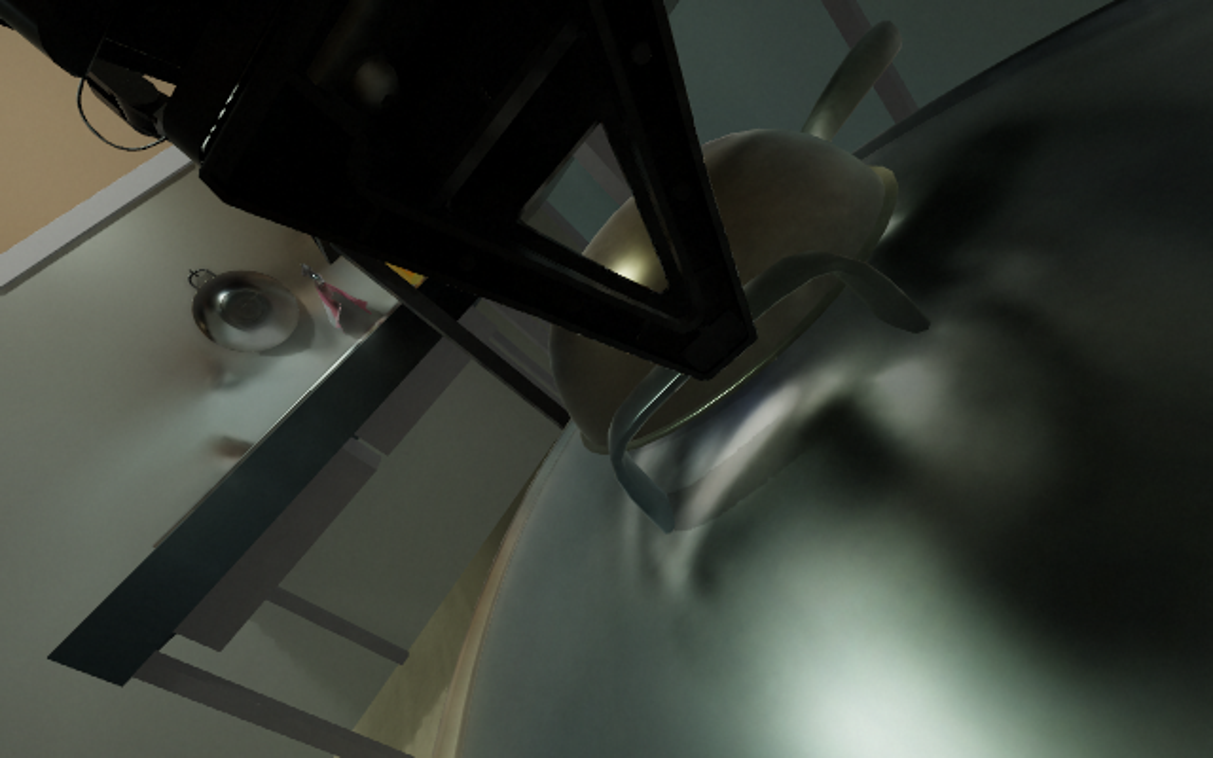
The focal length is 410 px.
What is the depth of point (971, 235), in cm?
11.7
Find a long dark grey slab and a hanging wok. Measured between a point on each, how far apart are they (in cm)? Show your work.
Long dark grey slab: pixel (232, 525), depth ≈ 90.8 cm
Hanging wok: pixel (237, 321), depth ≈ 134.1 cm
Difference in the image plane ≈ 63.7 cm
Depth difference = 134.1 - 90.8 = 43.3 cm
Distance = √(difference in the image plane² + depth difference²) = √(63.7² + 43.3²) = 77.0 cm
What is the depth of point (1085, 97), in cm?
12.4
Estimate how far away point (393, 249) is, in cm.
6.4
